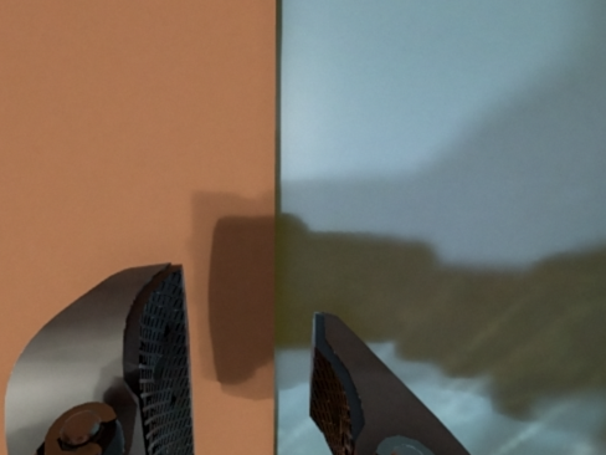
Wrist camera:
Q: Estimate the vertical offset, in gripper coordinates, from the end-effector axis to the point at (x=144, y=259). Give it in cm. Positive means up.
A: 1.6
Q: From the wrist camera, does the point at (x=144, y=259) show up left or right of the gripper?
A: left
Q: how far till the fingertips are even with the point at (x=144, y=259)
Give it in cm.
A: 0.8
